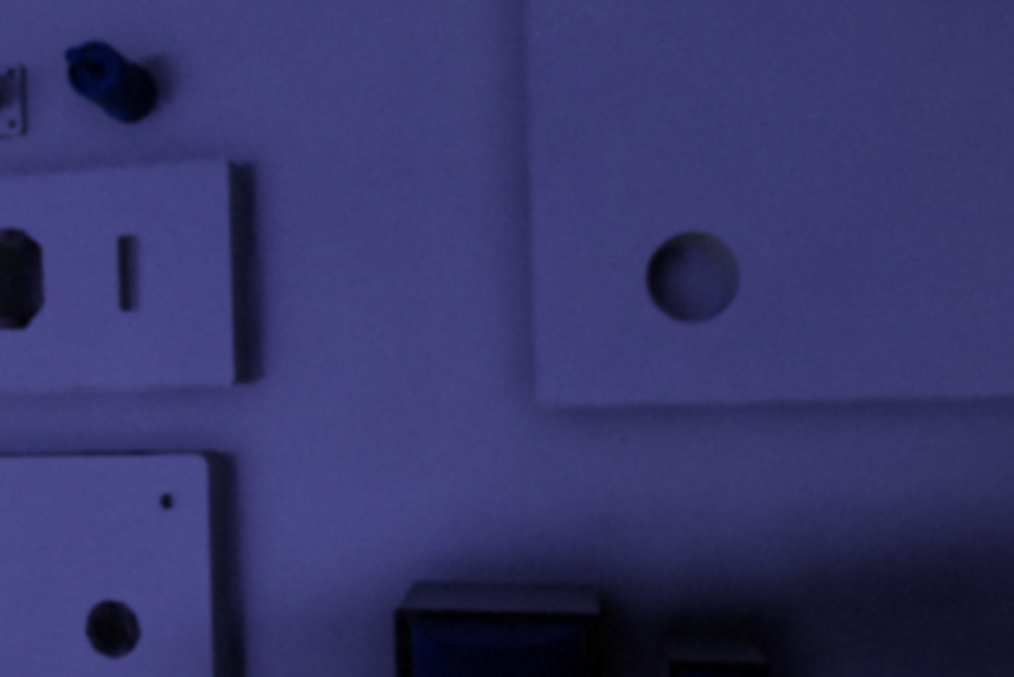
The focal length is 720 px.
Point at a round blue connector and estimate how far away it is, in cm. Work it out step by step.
Position in the image: (131, 90)
Edge pixels: (65, 51), (151, 108)
Span in the image = sqrt((151 - 65)^2 + (108 - 51)^2) = 103 px
True span: about 2.2 cm
Depth = focal length * true span / span in the image = 720 * 2.2 / 103 = 15.4 cm
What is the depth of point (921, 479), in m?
0.14
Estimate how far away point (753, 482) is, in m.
0.15
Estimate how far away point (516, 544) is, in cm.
15.8
